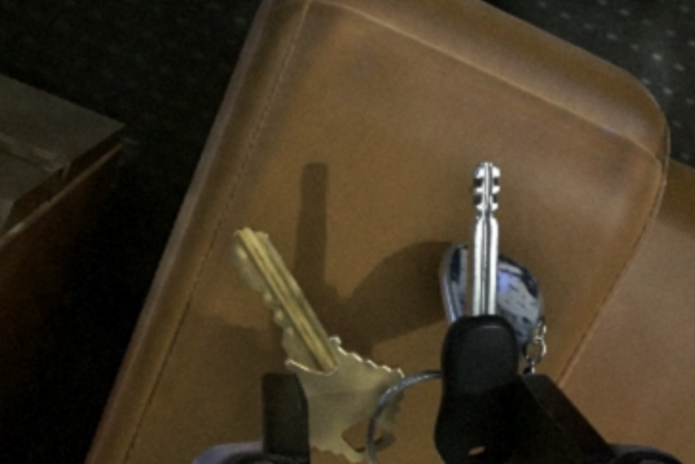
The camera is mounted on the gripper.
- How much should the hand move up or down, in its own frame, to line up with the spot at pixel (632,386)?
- 11 cm down.
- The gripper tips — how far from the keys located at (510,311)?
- ~3 cm.
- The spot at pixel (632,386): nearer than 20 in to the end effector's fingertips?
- Yes.
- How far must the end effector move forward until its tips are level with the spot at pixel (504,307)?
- ~2 cm.
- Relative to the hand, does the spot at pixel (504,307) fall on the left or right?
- Right.
